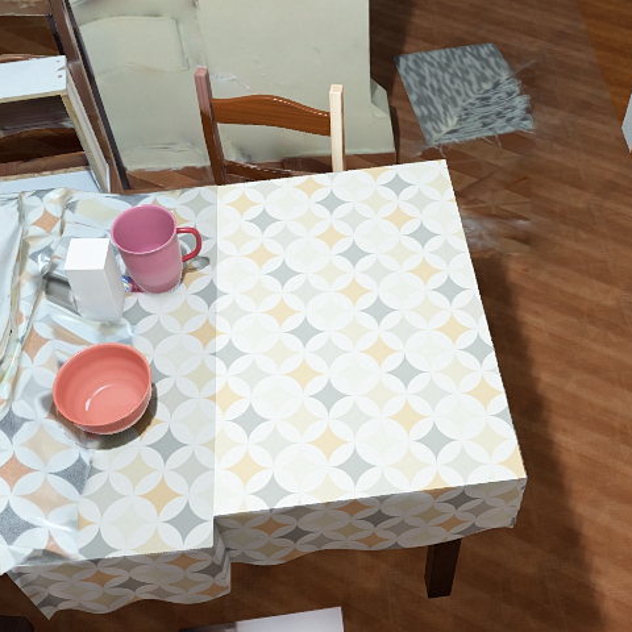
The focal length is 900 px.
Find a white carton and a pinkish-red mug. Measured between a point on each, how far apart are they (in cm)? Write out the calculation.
White carton: at (95, 281), depth ≈ 165.2 cm
Pinkish-red mug: at (136, 228), depth ≈ 176.7 cm
Gap across the image ≈ 11.7 cm
Depth gap = 176.7 - 165.2 = 11.5 cm
Total distance = √(gap across the image² + depth gap²) = √(11.7² + 11.5²) = 16.4 cm
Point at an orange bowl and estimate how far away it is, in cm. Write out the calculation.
Location: (109, 378)
Edge pixels: (52, 388), (151, 388)
Apparent size = 151 - 52 = 99 px
Real size ≈ 17.4 cm
Distance from the camera = focal length · real size / apparent size = 900 · 17.4 / 99 = 158.2 cm
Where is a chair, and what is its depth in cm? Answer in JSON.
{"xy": [228, 108], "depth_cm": 207.2}
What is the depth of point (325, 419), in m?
1.637
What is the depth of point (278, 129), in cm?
289.3
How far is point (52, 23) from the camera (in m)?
2.485
